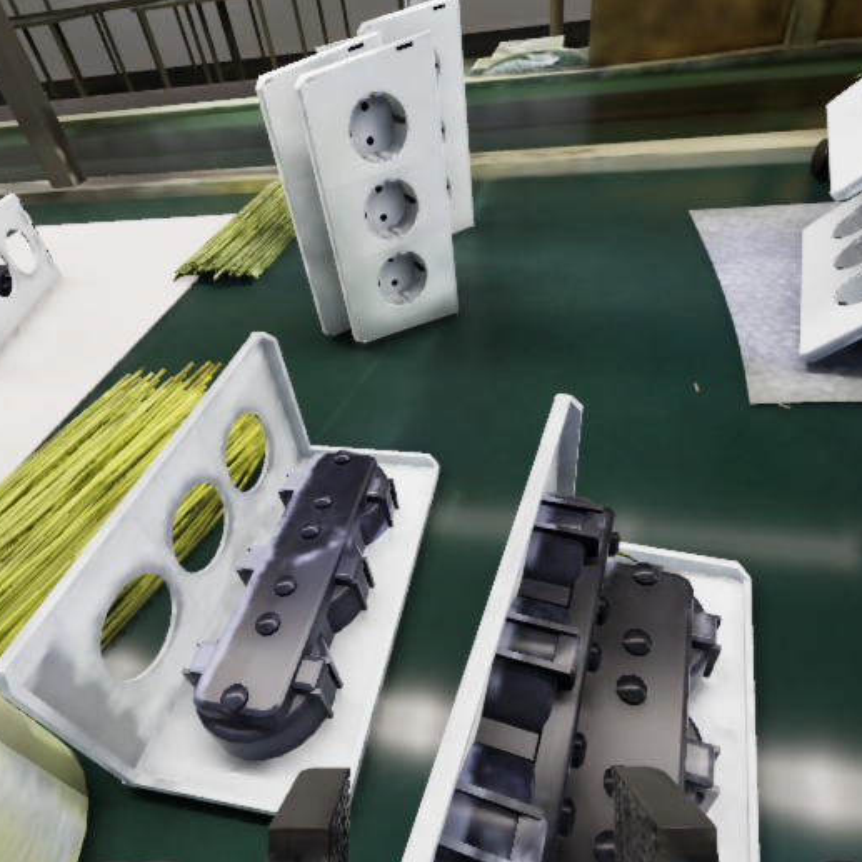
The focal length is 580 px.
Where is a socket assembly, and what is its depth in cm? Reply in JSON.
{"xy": [254, 684], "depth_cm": 21.2}
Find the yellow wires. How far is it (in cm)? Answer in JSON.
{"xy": [245, 242], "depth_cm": 56.3}
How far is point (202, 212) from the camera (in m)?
0.700
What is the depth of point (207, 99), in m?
1.256
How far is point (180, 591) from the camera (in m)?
0.240
